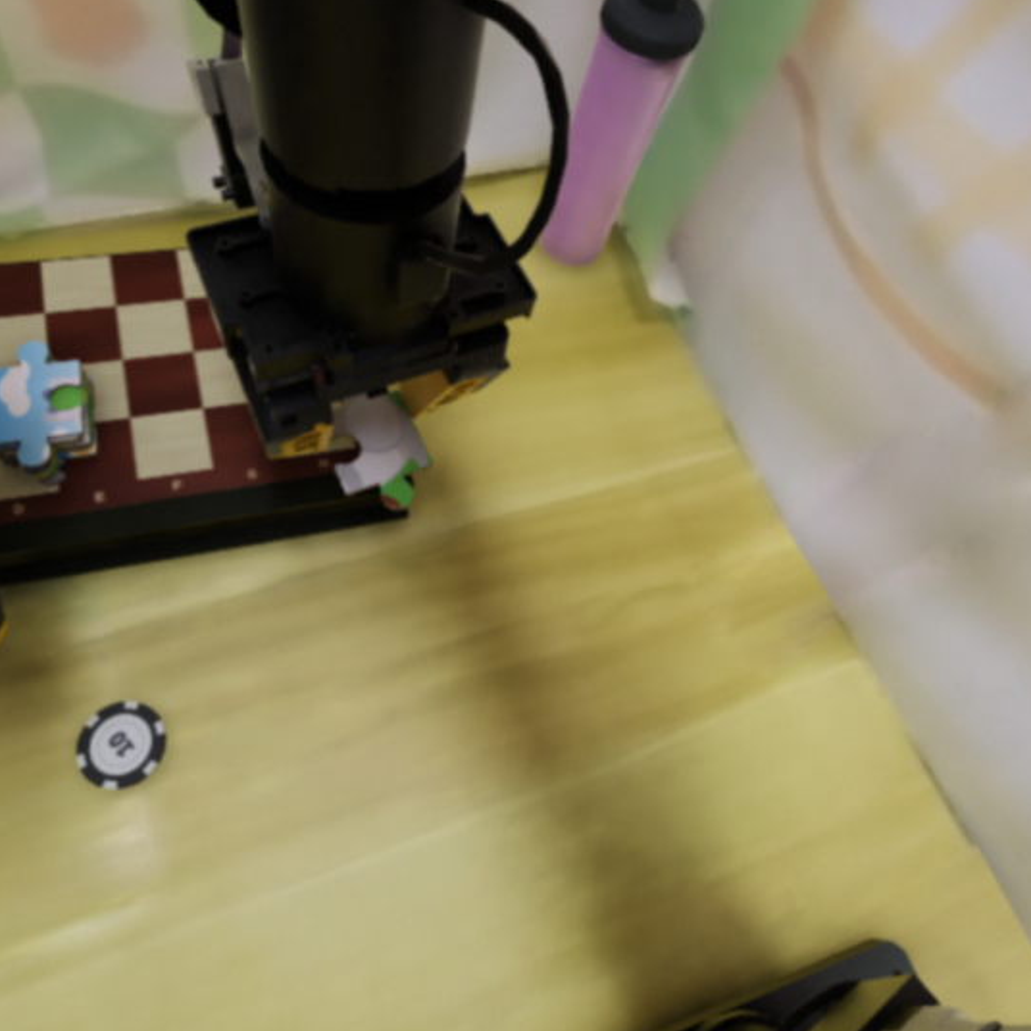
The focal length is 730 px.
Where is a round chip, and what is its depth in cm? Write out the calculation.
Position in the image: (129, 749)
Opposite edges: (76, 745), (164, 745)
Apparent span = 164 - 76 = 88 px
Real span: about 4.0 cm
Distance = focal length * real span / apparent span = 730 * 4.0 / 88 = 33.2 cm
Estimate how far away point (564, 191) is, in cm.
46.5
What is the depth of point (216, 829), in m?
0.34
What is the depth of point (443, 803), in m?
0.36
